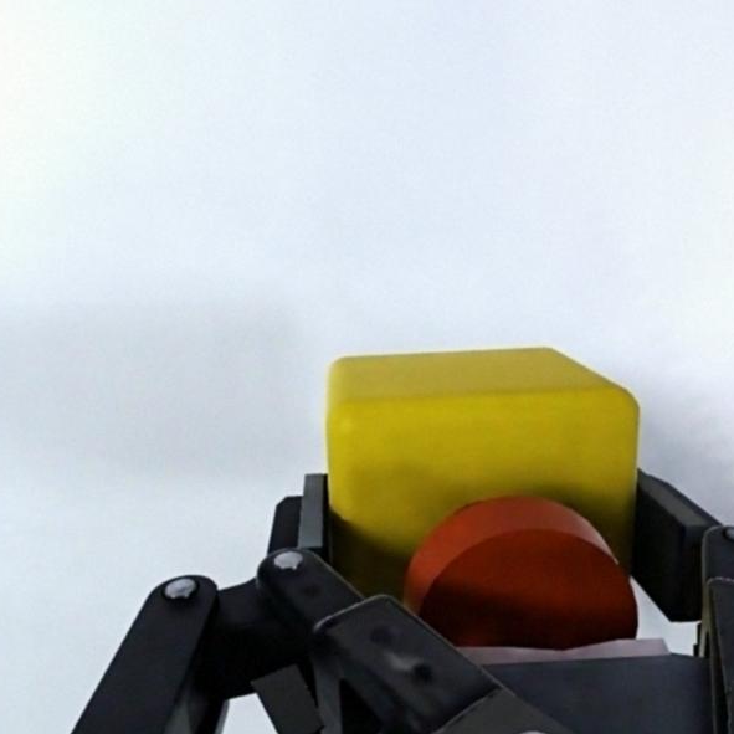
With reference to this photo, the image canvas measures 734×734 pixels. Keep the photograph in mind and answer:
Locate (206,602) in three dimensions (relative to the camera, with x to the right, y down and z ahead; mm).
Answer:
(-27, 40, 102)

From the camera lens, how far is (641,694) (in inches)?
3.22

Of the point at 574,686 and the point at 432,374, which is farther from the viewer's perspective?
the point at 432,374

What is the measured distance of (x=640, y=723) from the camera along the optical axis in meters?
0.077

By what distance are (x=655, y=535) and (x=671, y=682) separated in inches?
2.11

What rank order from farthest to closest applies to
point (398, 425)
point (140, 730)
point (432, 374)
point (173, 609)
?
point (432, 374)
point (398, 425)
point (173, 609)
point (140, 730)

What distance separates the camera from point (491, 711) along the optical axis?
7.0 cm

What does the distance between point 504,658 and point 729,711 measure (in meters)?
0.030

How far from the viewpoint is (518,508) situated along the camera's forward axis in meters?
0.112

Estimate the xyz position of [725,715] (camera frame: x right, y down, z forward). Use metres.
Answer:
(0.040, 0.040, 0.071)

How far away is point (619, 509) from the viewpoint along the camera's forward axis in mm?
137

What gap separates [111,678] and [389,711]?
41 millimetres

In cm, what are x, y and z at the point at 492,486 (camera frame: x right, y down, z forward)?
(2.7, 2.7, 13.4)

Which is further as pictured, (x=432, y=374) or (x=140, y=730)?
(x=432, y=374)

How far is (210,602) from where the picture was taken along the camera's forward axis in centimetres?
10.2

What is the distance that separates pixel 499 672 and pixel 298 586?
0.035 meters

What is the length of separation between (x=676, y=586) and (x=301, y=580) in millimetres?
78

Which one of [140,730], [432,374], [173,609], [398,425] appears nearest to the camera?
[140,730]

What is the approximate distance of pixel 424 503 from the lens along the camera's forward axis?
13.4cm

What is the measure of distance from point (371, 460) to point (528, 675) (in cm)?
5.5

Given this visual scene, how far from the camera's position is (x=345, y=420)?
0.426 feet

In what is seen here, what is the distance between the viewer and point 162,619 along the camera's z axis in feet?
0.324

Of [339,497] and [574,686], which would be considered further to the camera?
[339,497]
